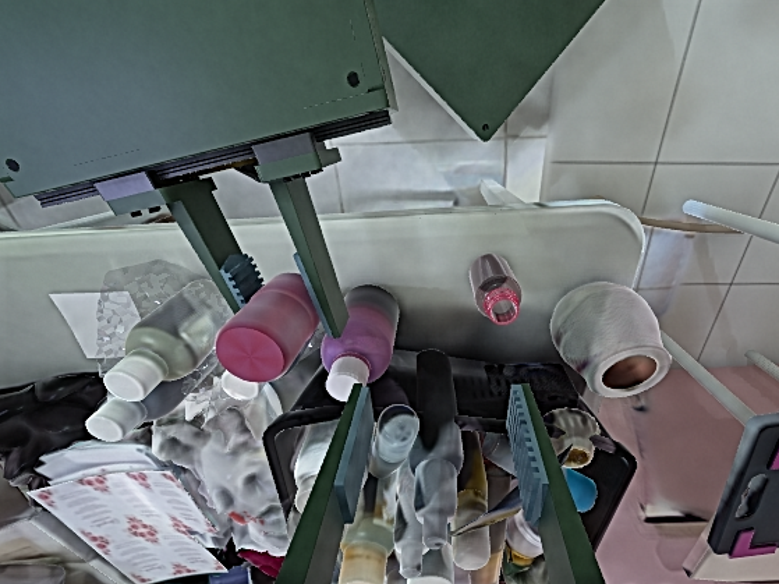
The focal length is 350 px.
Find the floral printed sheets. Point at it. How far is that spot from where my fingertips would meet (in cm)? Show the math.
Where the fingertips would meet: pixel (441, 406), depth ≈ 15.4 cm
Floral printed sheets: pixel (137, 505), depth ≈ 43.5 cm
Ahead = object depth − fingertip depth = 43.5 − 15.4 = 28.1 cm
Right of the fingertips ≈ -37.4 cm
Down from the fingertips ≈ 18.2 cm
Distance = √(ahead² + right² + down²) = √(28.1² + (-37.4)² + 18.2²) = 50.2 cm
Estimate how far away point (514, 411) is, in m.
0.14
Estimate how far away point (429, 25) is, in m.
0.61
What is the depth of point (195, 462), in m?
0.40
